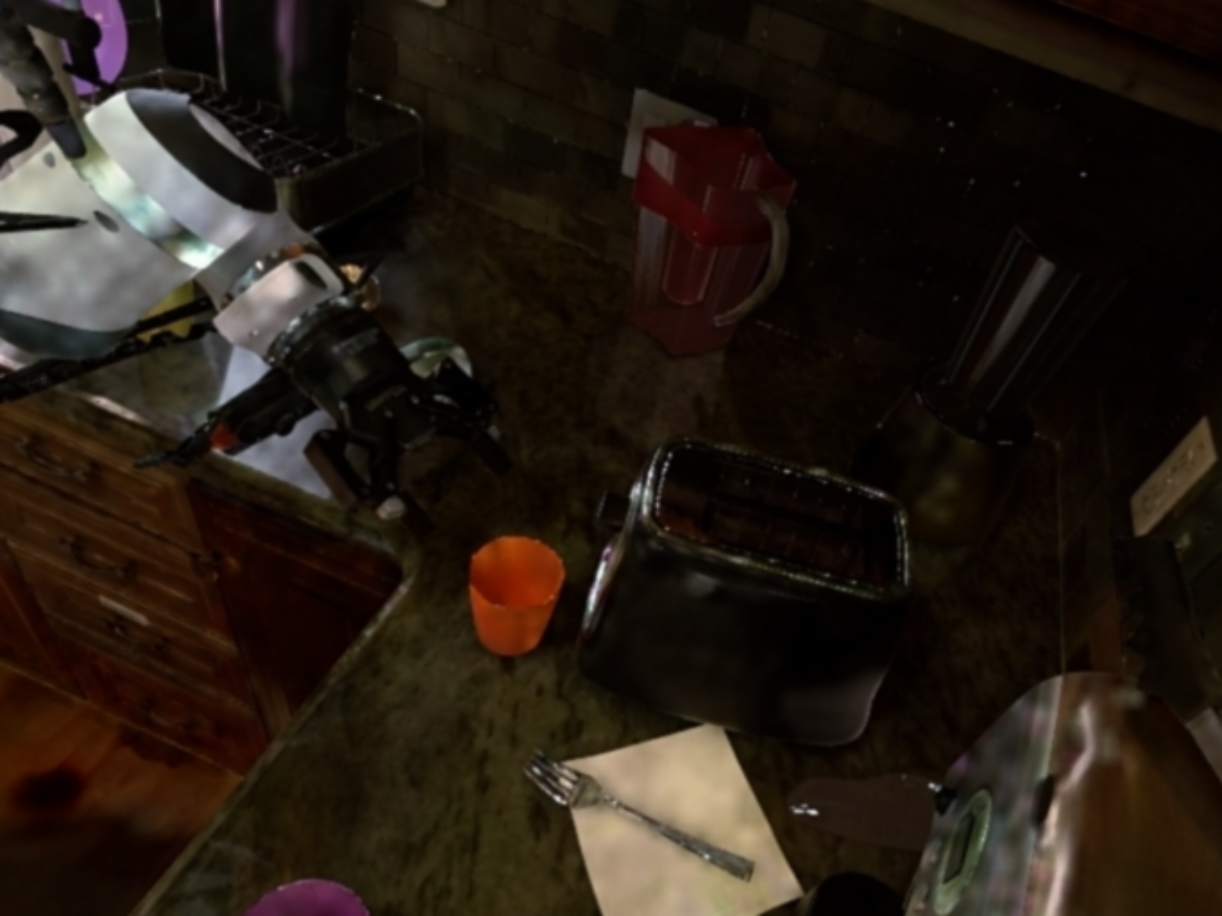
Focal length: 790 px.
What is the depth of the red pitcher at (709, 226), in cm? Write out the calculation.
True span: about 27.9 cm
Opposite edges: (694, 352), (721, 127)
Apparent span = sqrt((721 - 694)^2 + (352 - 127)^2) = 227 px
Distance from the camera = focal length * true span / apparent span = 790 * 27.9 / 227 = 97.1 cm
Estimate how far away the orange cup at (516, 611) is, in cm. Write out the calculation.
True span: about 10.0 cm
Opposite edges: (516, 537), (516, 654)
Apparent span = 654 - 537 = 117 px
Distance from the camera = focal length * true span / apparent span = 790 * 10.0 / 117 = 67.5 cm
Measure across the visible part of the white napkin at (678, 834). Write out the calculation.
True span: about 14.5 cm
Opposite edges: (588, 872), (756, 803)
Apparent span = sqrt((756 - 588)^2 + (872 - 803)^2) = 182 px
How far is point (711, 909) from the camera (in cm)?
57.6
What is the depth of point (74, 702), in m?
1.44
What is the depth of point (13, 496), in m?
0.96
